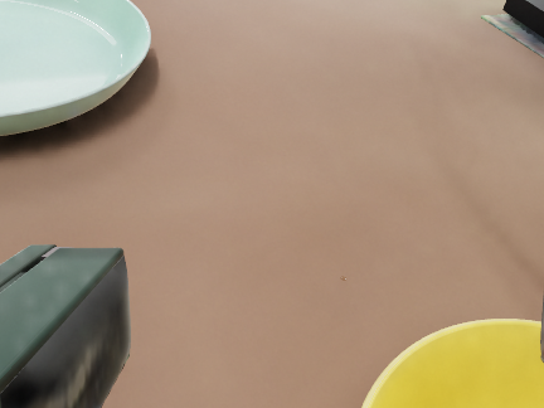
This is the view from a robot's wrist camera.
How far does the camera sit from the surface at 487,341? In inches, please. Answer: 7.2 inches
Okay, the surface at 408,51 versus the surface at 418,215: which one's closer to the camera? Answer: the surface at 418,215
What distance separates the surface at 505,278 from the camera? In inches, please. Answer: 10.6 inches
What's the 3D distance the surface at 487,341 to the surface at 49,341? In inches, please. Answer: 5.8 inches
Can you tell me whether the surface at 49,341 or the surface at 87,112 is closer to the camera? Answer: the surface at 49,341
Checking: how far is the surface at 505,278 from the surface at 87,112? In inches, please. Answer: 8.5 inches
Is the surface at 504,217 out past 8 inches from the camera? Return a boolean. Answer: true
